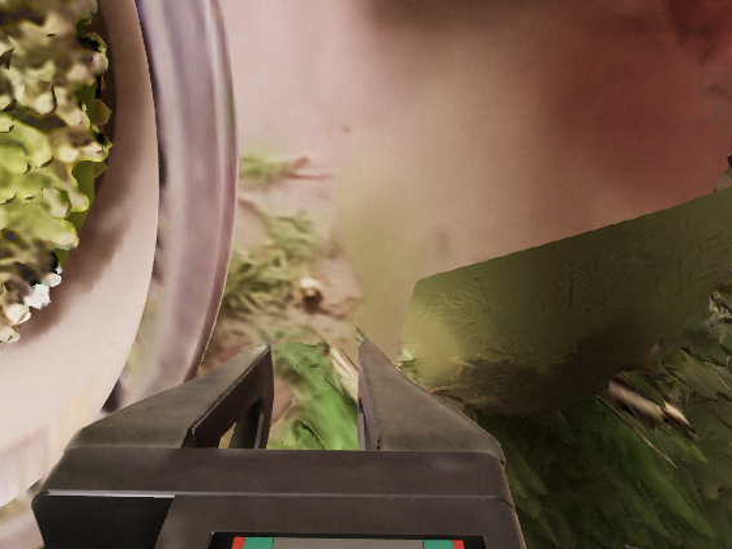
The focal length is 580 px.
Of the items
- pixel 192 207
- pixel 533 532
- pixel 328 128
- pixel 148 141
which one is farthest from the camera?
pixel 533 532

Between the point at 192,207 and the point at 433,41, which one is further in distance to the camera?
the point at 433,41

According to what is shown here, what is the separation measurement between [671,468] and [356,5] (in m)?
0.36

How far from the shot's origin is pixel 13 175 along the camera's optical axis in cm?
26.2

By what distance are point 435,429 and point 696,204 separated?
0.807 ft

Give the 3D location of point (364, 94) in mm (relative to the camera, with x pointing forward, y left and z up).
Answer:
(311, 1, 96)

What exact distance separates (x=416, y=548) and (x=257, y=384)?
7.7 cm

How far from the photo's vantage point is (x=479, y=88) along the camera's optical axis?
309 millimetres

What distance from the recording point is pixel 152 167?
287mm

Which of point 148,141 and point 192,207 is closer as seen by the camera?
point 192,207

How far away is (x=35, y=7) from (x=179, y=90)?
0.13m

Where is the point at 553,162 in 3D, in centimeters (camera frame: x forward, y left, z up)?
(32.6, -10.4, 6.2)

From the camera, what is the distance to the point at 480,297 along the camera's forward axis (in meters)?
0.30

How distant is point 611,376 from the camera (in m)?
0.33

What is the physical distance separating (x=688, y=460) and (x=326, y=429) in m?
0.25

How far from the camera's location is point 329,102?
0.31 metres

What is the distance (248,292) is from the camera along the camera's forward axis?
36.1 centimetres

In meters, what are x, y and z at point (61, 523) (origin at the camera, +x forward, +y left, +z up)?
(0.081, 0.043, -0.036)

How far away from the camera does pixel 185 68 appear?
16.4 centimetres

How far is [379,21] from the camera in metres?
0.29

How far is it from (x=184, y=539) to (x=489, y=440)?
0.05 meters

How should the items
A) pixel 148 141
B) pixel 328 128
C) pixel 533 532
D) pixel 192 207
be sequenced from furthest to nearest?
pixel 533 532 > pixel 328 128 > pixel 148 141 > pixel 192 207
